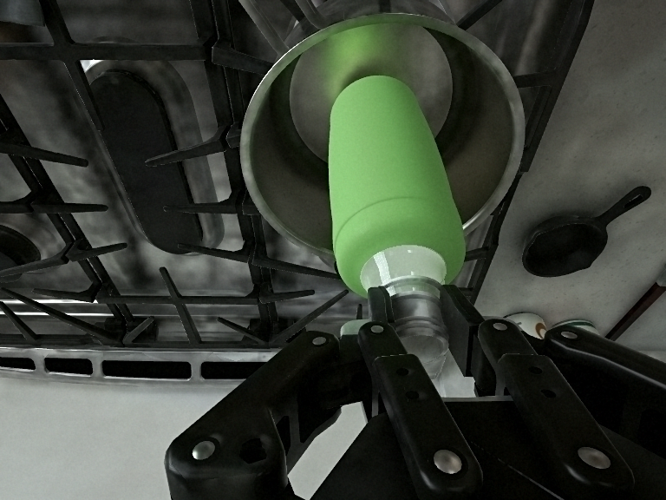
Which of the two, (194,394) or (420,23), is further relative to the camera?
(194,394)

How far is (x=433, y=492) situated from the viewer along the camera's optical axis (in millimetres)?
64

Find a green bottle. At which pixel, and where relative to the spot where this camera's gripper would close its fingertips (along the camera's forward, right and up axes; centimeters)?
[380, 161], offset (2.7, -1.0, 7.0)

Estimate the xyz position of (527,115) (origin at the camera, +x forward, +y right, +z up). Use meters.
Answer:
(0.366, 0.183, 0.126)

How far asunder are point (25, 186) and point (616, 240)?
726 mm

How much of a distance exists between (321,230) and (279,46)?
141 millimetres

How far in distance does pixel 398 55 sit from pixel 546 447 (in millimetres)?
280

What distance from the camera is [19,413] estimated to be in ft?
1.951

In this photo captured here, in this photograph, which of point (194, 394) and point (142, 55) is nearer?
point (142, 55)

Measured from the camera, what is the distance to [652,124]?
1.242ft

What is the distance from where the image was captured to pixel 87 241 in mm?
471

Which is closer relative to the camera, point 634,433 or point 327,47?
point 634,433

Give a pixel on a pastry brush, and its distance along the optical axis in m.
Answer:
(636, 309), 0.567 m

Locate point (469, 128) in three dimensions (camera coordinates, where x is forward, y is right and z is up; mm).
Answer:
(308, 108, 96)

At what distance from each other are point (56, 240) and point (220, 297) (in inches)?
9.67

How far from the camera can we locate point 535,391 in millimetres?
86

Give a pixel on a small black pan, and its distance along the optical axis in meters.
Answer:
(568,245), 0.487 meters

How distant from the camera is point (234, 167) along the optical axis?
1.300ft

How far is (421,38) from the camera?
0.916 feet

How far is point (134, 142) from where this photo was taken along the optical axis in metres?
0.403
